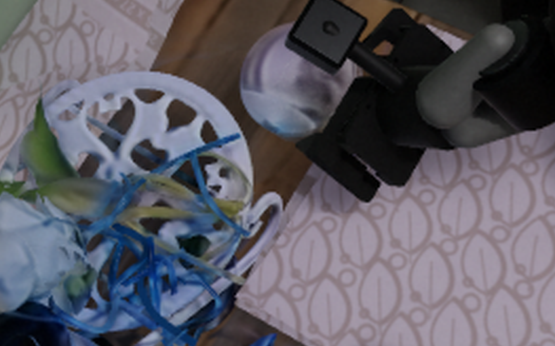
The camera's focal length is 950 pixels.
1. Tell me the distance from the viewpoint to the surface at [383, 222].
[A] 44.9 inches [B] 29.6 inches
[B]
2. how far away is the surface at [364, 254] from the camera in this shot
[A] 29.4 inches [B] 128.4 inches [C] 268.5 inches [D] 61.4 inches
[A]
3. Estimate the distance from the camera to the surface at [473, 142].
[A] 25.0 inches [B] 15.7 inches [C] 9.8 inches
[A]
